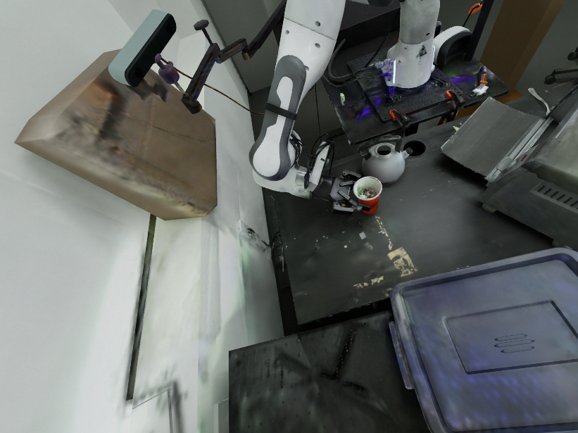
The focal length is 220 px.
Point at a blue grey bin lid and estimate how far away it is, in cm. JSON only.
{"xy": [502, 379], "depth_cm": 35.4}
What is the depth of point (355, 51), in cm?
108.9
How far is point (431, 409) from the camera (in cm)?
34.7
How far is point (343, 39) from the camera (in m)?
1.07
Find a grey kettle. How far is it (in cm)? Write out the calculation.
Position in the image: (374, 165)
Opposite edges: (361, 165), (408, 155)
Apparent size = sqrt((408 - 361)**2 + (165 - 155)**2) = 48 px
True size ~ 14.4 cm
Distance = focal length * true size / apparent size = 220 * 14.4 / 48 = 66.0 cm
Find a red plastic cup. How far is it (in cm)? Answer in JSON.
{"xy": [360, 184], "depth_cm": 62.9}
